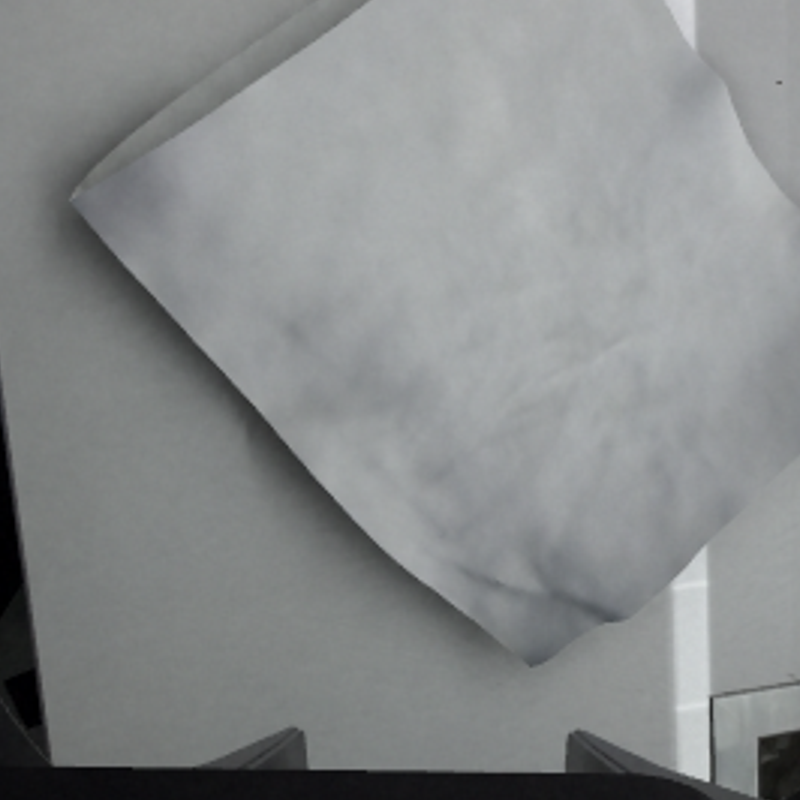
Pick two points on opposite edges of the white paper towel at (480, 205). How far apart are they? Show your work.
Physical span ≈ 18.3 cm
Edges: (309, 6), (742, 511)
Span in pixels = √((742 − 309)² + (511 − 6)²) = 665 px
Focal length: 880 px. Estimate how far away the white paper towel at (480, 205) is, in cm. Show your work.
Depth = focal length × physical span / span in pixels = 880 × 18.3 / 665 = 24.2 cm
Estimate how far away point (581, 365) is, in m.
0.246
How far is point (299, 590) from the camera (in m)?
0.259
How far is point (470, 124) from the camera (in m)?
0.240
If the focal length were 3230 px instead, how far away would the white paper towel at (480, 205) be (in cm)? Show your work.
Depth = focal length × physical span / span in pixels = 3230 × 18.3 / 665 = 88.9 cm
